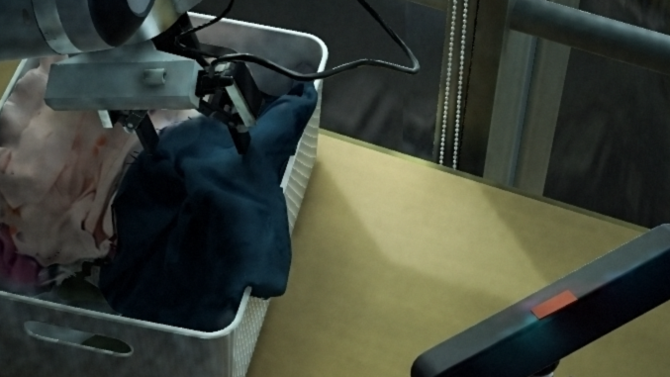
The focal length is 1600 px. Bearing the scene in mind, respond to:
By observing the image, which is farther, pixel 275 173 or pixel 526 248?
pixel 526 248

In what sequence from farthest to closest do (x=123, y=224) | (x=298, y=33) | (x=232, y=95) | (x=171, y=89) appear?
(x=298, y=33), (x=123, y=224), (x=232, y=95), (x=171, y=89)

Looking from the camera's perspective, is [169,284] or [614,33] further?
[614,33]

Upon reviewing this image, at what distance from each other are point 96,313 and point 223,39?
376 millimetres

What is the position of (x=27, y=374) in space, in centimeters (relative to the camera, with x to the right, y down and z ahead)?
(-28.9, 17.5, 150.3)

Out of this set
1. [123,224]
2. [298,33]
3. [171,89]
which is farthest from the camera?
[298,33]

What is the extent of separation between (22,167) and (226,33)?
259 millimetres

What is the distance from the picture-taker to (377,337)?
1568 millimetres

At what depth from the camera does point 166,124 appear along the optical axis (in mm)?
1544

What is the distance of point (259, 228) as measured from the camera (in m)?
1.44

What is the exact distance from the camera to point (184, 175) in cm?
148.8

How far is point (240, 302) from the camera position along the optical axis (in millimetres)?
1396

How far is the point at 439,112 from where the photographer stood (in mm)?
1725

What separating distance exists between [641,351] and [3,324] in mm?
613

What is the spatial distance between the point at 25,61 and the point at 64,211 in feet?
0.53

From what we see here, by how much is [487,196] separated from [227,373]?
39.5cm

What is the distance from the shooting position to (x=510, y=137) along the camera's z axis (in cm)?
189.5

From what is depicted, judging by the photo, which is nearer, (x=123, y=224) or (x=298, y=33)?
(x=123, y=224)

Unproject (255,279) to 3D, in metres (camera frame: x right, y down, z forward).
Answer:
(-0.069, 0.080, 1.402)

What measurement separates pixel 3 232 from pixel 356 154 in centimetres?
39.4

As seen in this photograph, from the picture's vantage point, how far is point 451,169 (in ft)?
5.61

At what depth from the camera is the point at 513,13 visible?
1618 mm

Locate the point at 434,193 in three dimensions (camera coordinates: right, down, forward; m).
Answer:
(0.106, 0.005, 1.688)
